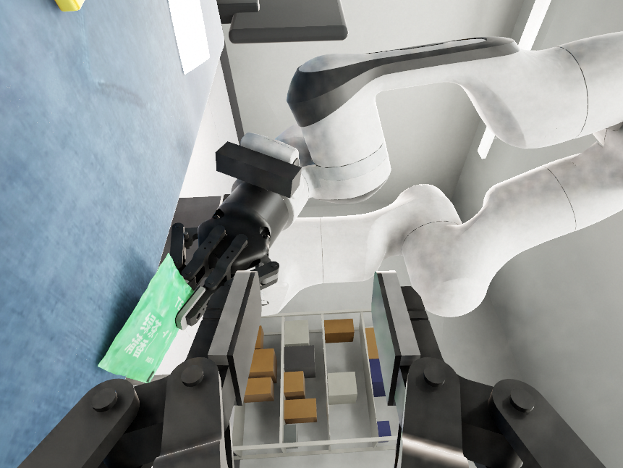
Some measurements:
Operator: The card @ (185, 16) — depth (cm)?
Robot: The card @ (185, 16) sits about 45.3 cm away.
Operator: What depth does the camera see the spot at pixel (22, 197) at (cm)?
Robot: 19.1 cm.
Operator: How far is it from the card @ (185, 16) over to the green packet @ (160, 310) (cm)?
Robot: approx 37.0 cm
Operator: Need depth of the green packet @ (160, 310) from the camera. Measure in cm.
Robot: 29.9 cm from the camera.
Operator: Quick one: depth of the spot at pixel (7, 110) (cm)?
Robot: 18.3 cm from the camera.
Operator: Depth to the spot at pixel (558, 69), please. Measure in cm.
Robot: Maybe 37.4 cm.
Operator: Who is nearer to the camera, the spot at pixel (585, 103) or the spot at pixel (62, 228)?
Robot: That's the spot at pixel (62, 228).
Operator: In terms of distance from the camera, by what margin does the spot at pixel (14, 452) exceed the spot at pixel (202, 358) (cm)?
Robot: It's 8.9 cm deeper.
